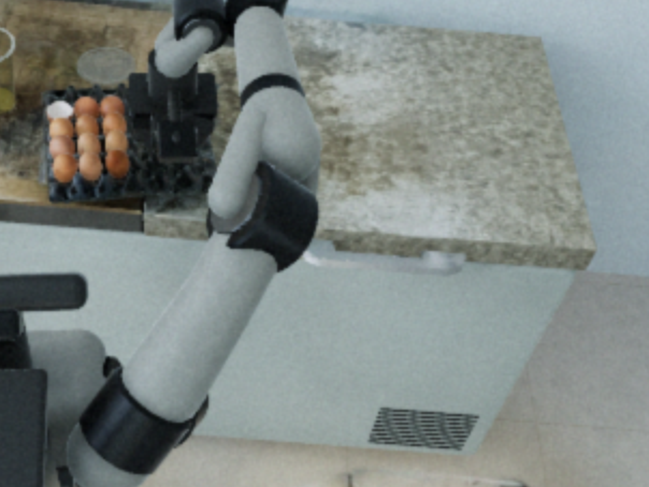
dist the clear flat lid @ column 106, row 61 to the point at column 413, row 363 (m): 0.86
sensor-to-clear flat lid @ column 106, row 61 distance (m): 1.75
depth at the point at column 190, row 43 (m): 0.96
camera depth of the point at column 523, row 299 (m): 1.70
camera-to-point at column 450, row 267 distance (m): 1.55
